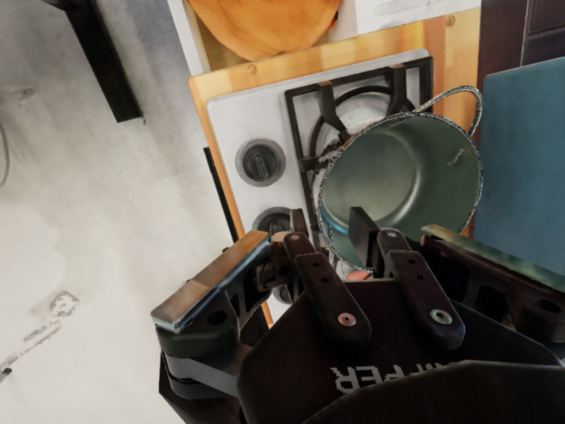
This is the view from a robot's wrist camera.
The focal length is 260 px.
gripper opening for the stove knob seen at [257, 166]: 3.6 cm
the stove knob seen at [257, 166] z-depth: 25.3 cm
